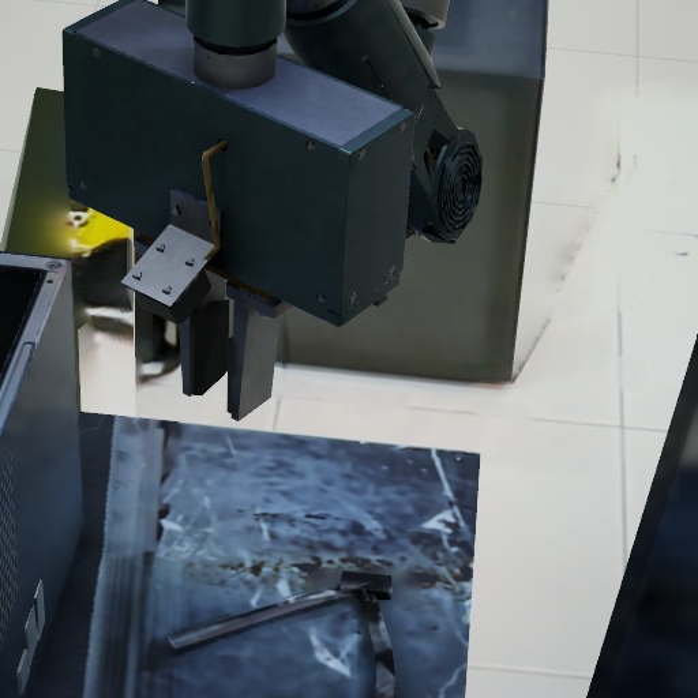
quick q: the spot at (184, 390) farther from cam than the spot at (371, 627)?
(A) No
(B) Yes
A
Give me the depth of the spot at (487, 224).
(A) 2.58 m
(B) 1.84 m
A
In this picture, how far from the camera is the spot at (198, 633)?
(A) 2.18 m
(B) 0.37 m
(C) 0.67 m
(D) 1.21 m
D
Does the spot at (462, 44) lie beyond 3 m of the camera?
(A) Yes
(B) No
B
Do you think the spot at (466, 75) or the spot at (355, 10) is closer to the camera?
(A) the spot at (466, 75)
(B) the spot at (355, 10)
B
